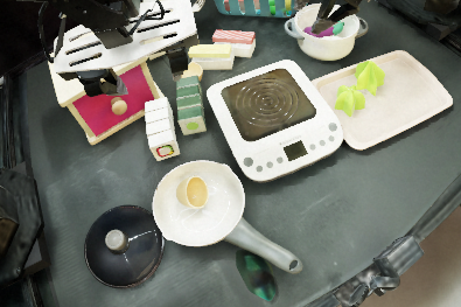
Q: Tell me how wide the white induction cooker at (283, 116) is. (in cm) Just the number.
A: 15.5
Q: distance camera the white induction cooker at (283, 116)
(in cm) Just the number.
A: 45.7
